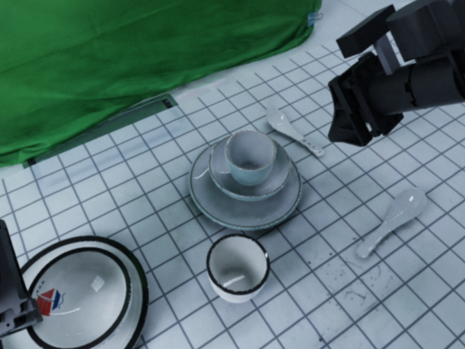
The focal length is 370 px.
In reality, the pale blue cup @ (261,152) is 2.7 in wide.
Edge to edge, the white cup @ (236,278) spans 3.0 in.
